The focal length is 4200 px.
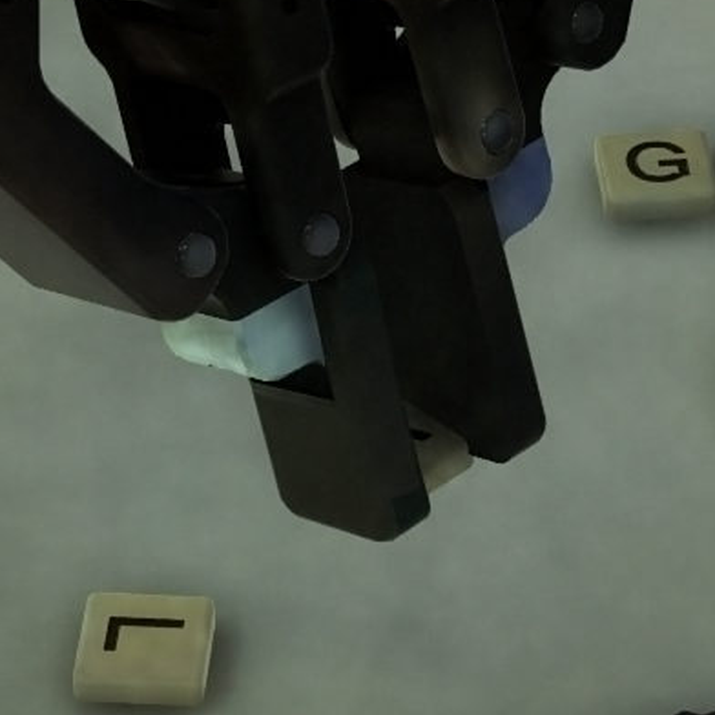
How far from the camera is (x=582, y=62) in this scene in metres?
0.518

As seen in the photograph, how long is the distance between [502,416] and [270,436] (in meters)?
0.029

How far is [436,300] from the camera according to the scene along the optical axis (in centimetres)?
52.3

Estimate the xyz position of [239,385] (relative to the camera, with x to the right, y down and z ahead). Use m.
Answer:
(-0.019, 0.005, 0.675)

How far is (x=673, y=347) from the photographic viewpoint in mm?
681

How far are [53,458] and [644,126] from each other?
131mm

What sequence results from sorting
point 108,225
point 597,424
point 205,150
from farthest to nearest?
point 597,424 → point 205,150 → point 108,225

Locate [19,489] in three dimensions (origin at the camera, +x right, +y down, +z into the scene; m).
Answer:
(-0.053, 0.021, 0.656)

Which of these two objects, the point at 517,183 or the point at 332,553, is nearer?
the point at 517,183

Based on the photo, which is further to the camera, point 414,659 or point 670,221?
point 670,221

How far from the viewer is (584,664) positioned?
2.047 ft

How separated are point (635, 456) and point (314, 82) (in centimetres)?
18.5

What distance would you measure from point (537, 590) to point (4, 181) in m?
0.194

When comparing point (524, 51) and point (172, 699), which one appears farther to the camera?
point (172, 699)

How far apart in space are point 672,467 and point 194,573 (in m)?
0.078

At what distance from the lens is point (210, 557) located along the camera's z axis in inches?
25.33

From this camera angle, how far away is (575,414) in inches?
26.32

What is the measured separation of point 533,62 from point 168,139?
0.156 feet

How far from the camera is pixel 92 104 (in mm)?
736

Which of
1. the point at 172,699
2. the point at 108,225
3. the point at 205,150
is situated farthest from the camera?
the point at 172,699

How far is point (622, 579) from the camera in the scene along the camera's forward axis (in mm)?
638

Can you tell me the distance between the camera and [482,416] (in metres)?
0.528

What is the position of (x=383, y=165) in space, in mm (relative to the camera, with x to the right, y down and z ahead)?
(3, -24, 522)
